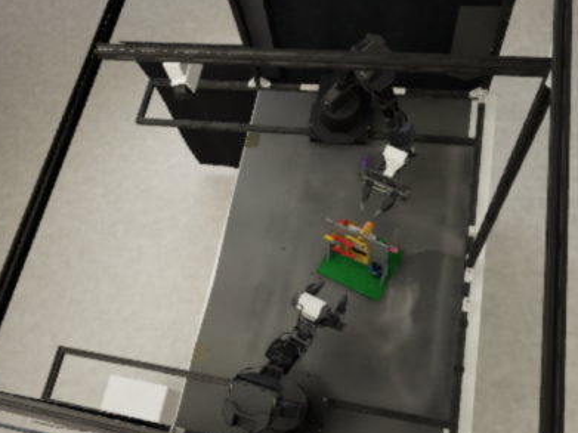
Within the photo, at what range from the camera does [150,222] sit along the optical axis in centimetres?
264.3

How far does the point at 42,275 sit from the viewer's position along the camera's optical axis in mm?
2610

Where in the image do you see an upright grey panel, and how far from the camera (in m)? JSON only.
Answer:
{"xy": [362, 280], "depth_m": 1.583}

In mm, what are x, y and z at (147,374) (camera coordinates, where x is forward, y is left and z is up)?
(2320, 625, -696)

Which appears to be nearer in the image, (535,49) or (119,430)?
(119,430)

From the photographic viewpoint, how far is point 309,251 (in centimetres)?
165.4

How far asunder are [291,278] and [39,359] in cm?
149.1

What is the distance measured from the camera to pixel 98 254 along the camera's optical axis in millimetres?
2610

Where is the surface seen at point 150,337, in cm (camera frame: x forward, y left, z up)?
(239.0, 62.9, -54.8)

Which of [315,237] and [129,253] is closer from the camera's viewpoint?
[315,237]

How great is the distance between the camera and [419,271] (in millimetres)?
1578

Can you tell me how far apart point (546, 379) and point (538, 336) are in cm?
174.0

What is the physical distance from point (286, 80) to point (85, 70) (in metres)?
1.106

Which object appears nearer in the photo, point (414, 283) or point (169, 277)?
point (414, 283)

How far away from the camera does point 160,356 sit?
2346 mm

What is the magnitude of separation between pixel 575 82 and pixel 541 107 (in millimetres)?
2032

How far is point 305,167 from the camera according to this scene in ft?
5.842

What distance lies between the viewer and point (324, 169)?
69.59 inches
